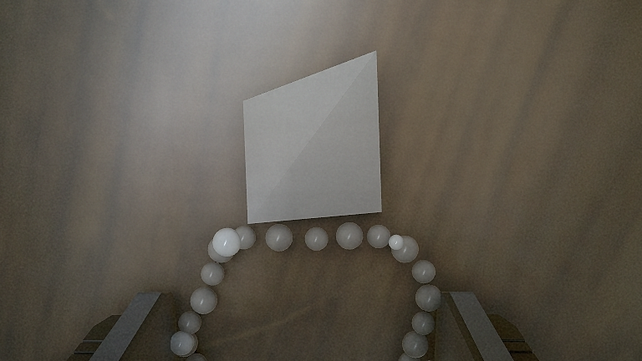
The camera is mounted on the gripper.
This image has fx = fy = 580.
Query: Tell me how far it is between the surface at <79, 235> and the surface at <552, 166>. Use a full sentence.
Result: The direct distance between the surface at <79, 235> and the surface at <552, 166> works out to 103 millimeters.
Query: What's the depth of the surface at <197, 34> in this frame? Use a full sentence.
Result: The surface at <197, 34> appears at a camera distance of 117 millimeters.
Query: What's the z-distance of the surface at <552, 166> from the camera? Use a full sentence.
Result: From the lens, the surface at <552, 166> is about 122 millimeters away.
